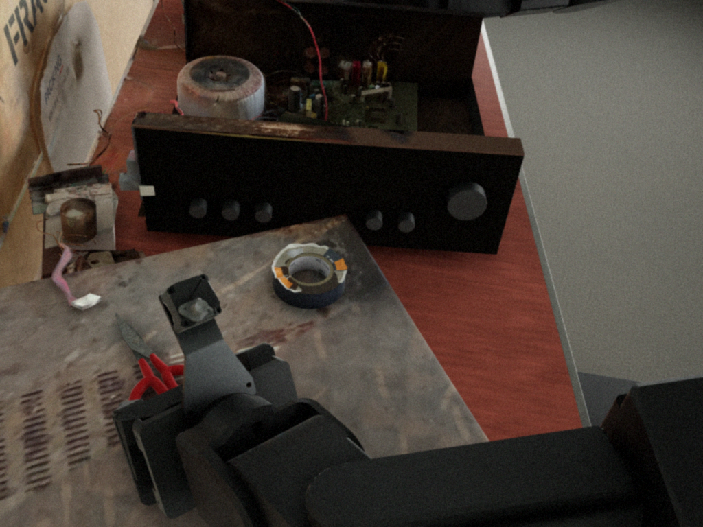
Which one is farther, camera-wise: the surface at (x=484, y=59) or the red handled small scissors at (x=137, y=350)? Reply in plain English. I'd go with the surface at (x=484, y=59).
How far back from the surface at (x=422, y=285) is the surface at (x=406, y=9) along the optical axis in millimetres? Reply in plain English. Around 154 mm, I think.
How far does the pink ribbon cable at (x=85, y=305) lie from the point of view of this shot in millimetres? Reply in plain English. 647 mm from the camera.
How far is it from the surface at (x=601, y=235) over to the pink ribbon cable at (x=85, y=305) in millimetres? Reply in plain English. Approximately 1847 mm.
